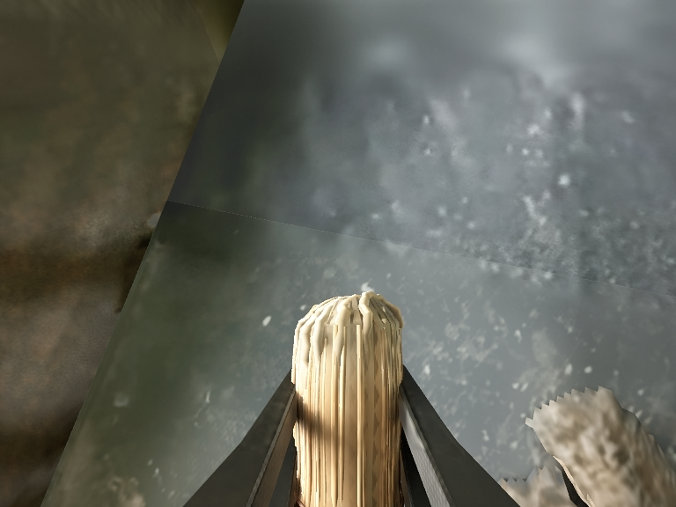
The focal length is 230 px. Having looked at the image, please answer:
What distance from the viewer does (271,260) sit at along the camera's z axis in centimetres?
18.7

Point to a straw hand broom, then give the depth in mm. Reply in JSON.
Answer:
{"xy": [339, 460], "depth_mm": 65}

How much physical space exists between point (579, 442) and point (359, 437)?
0.572 feet

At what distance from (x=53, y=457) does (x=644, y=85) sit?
2.413 feet

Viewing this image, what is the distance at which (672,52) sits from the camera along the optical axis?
0.695 ft

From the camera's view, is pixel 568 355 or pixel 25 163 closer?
pixel 568 355

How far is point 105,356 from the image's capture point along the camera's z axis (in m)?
0.171

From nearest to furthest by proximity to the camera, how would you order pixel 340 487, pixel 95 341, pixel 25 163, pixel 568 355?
pixel 340 487, pixel 568 355, pixel 25 163, pixel 95 341

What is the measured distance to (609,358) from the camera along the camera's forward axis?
0.525ft

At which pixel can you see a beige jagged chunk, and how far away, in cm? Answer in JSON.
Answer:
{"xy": [623, 459], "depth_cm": 13.9}

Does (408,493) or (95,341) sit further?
(95,341)

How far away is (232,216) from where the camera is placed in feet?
0.640

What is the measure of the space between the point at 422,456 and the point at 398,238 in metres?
0.148

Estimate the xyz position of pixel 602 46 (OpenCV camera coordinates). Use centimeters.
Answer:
(24.3, -19.1, 21.6)

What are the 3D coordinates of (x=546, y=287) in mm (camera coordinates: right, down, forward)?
(152, 25, 172)

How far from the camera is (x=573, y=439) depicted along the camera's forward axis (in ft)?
0.475

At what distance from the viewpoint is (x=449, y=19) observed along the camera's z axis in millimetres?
229

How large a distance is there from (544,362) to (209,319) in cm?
24.1

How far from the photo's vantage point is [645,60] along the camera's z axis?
0.211 meters
